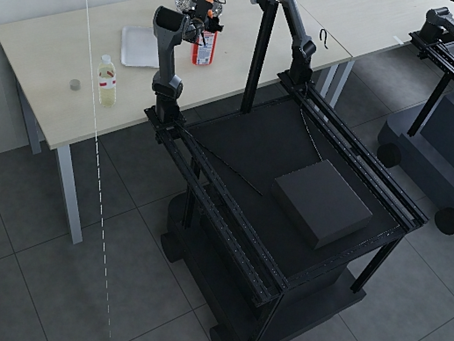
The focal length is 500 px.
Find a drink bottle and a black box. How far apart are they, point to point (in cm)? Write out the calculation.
Drink bottle: pixel (109, 101), depth ≈ 182.9 cm
Black box: pixel (317, 219), depth ≈ 159.7 cm
Gap across the image ≈ 83.0 cm
Depth gap = 182.9 - 159.7 = 23.2 cm
Total distance = √(gap across the image² + depth gap²) = √(83.0² + 23.2²) = 86.2 cm
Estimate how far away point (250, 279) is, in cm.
148.1
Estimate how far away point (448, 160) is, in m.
2.65
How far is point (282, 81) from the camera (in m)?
2.06
